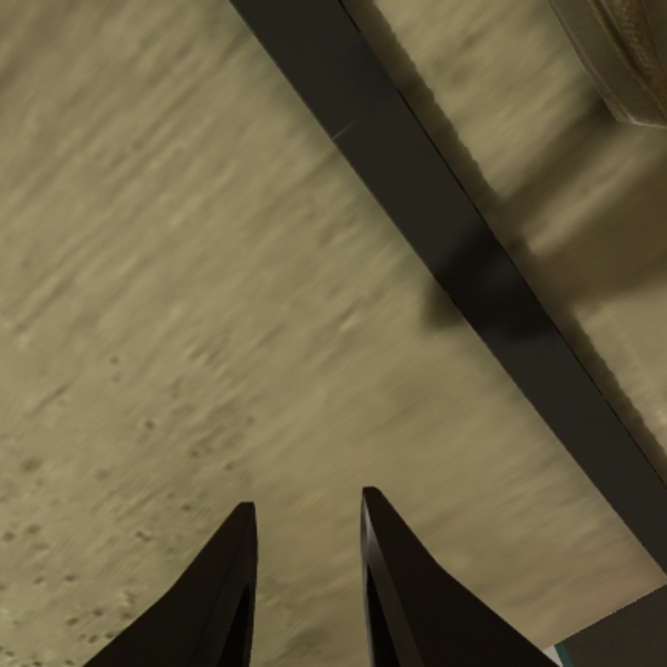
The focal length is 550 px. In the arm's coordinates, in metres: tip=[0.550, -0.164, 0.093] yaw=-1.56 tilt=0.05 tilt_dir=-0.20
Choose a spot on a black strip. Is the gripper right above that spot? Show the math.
Black strip: at (327, 79)
Where the gripper would land: (309, 413)
Error right in the image ≈ 0.005 m
Error up in the image ≈ 0.081 m
Image right, in the arm's axes = (cos(yaw), sin(yaw)) = (cos(-1.56), sin(-1.56)) = (0.011, -1.000)
Image up, in the arm's axes = (-sin(yaw), cos(yaw)) = (1.000, 0.011)
Move = error right * image right + error up * image up = 0.005 * (0.011, -1.000) + 0.081 * (1.000, 0.011) = (0.081, -0.004) m
Goal = tip + move = (0.550, -0.164) + (0.081, -0.004) = (0.631, -0.168) m
Length of the move = sqrt(0.081^2 + (-0.004)^2) = 0.081 m
Lined up (within 0.02 m)? 0.081 >= 0.02, so no
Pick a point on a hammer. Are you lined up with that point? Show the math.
Hammer: at (621, 36)
Where the gripper would land: (309, 413)
Error right in the image ≈ 0.054 m
Error up in the image ≈ 0.088 m
Image right, in the arm's axes = (cos(yaw), sin(yaw)) = (cos(-1.56), sin(-1.56)) = (0.011, -1.000)
Image up, in the arm's axes = (-sin(yaw), cos(yaw)) = (1.000, 0.011)
Move = error right * image right + error up * image up = 0.054 * (0.011, -1.000) + 0.088 * (1.000, 0.011) = (0.089, -0.053) m
Goal = tip + move = (0.550, -0.164) + (0.089, -0.053) = (0.639, -0.217) m
Length of the move = sqrt(0.089^2 + (-0.053)^2) = 0.104 m
Lined up (within 0.02 m)? 0.104 >= 0.02, so no
